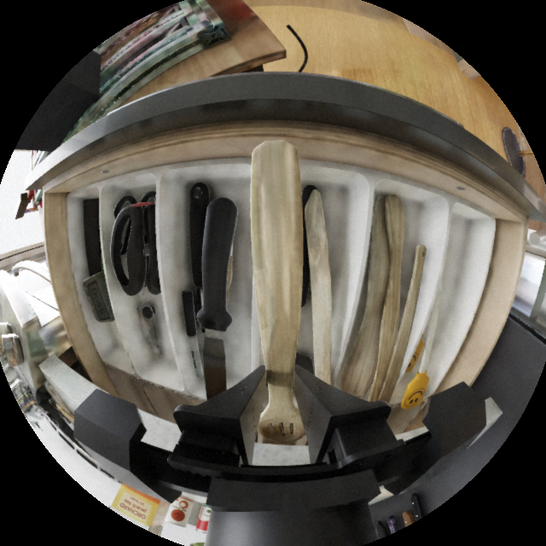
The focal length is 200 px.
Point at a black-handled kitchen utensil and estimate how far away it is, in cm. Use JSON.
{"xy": [219, 317], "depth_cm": 18.6}
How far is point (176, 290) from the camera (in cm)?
19.6
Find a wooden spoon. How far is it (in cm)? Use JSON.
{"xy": [393, 296], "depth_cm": 17.7}
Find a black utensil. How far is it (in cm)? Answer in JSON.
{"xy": [137, 246], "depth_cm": 16.5}
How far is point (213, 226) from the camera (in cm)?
16.8
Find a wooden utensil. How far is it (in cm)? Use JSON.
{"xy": [269, 188], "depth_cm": 7.7}
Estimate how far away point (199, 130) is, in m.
0.097
